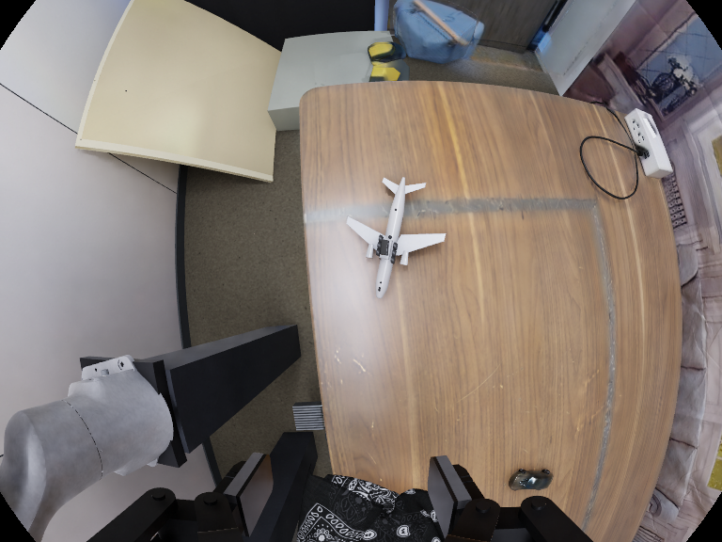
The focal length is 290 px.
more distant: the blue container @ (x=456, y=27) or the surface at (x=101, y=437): blue container @ (x=456, y=27)
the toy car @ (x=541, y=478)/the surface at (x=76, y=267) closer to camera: toy car @ (x=541, y=478)
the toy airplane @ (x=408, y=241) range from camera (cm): 33
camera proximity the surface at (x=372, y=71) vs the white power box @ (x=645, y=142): white power box @ (x=645, y=142)
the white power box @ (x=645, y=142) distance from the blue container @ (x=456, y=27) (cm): 113
